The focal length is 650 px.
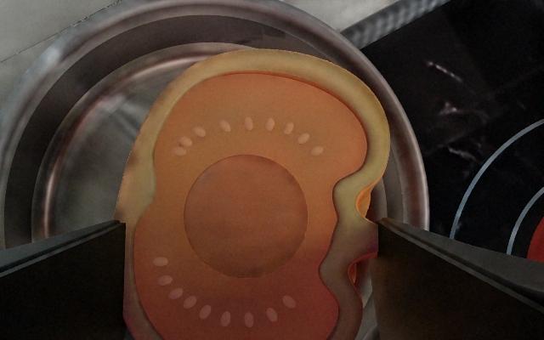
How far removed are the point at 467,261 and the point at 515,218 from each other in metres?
0.106

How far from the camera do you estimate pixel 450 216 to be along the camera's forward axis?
0.167 m

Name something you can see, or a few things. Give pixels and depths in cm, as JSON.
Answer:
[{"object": "orange pumpkin", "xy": [307, 133], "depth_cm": 11.7}]

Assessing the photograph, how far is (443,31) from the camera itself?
0.173 m

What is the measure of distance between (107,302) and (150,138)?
0.030 metres

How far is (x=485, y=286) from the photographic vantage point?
0.202 ft

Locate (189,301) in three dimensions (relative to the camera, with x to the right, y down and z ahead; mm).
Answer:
(-14, 23, 112)

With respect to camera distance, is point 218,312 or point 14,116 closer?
point 218,312

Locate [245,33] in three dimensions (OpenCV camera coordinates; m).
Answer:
(-0.006, -0.033, 0.157)

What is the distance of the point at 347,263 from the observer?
4.46 inches

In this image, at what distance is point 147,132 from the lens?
116 mm

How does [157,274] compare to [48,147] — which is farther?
[48,147]

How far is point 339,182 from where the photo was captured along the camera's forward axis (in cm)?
11.5

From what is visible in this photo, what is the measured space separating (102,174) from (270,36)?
0.181 feet

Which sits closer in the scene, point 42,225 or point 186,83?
point 186,83

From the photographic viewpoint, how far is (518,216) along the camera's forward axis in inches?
6.61

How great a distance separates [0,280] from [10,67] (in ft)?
0.403

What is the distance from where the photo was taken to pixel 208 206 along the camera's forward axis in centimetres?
11.5
